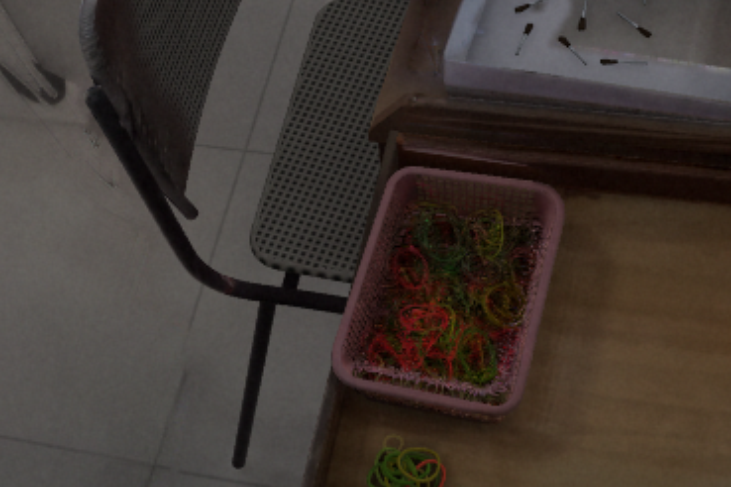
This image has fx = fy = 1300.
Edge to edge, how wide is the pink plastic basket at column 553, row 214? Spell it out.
Sixteen centimetres.
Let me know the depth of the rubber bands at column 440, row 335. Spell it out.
One hundred twelve centimetres.
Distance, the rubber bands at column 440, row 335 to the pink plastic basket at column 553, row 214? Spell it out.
Fifteen centimetres.
